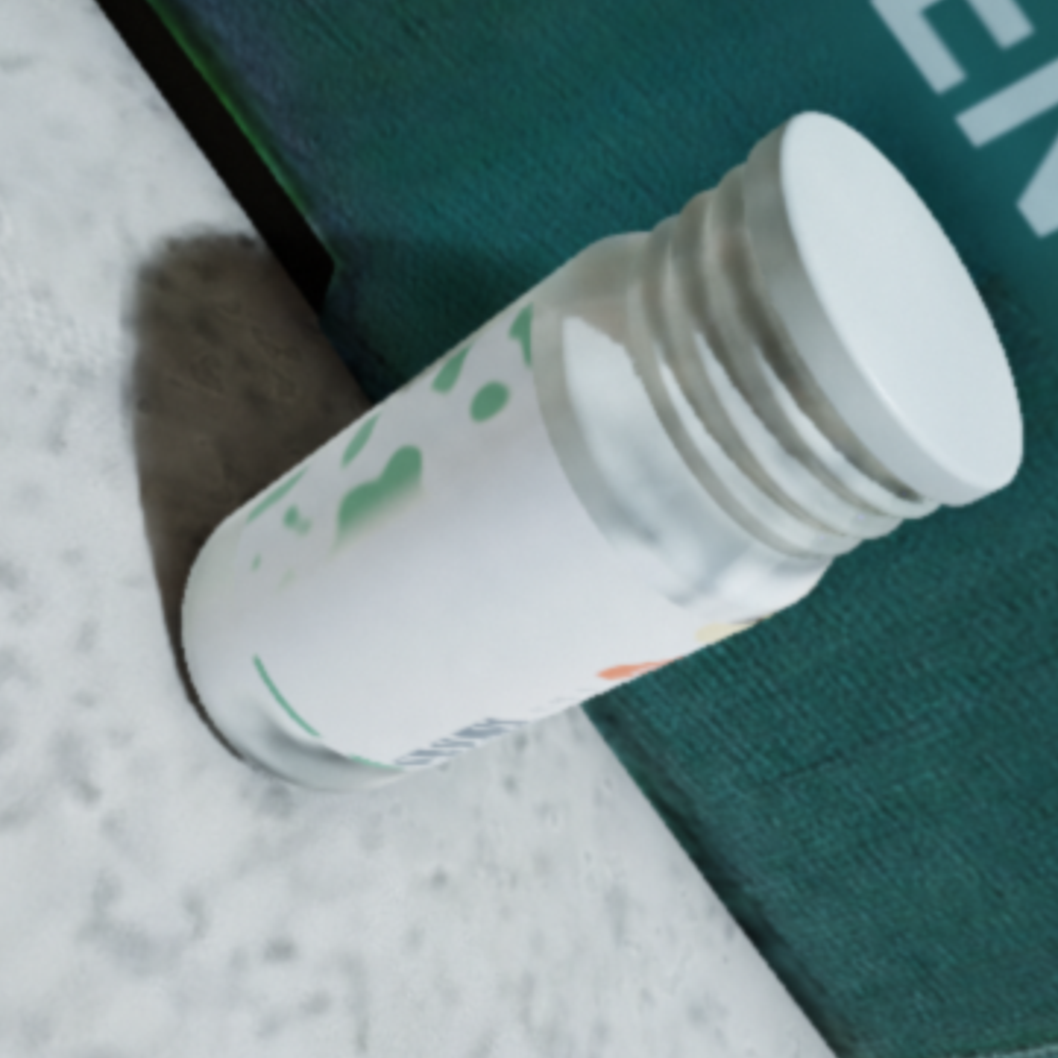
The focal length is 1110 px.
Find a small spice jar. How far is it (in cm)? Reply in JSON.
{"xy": [575, 561], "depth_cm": 10.7}
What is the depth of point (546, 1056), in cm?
15.9
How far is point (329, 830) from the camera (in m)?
0.15
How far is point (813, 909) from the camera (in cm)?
19.2
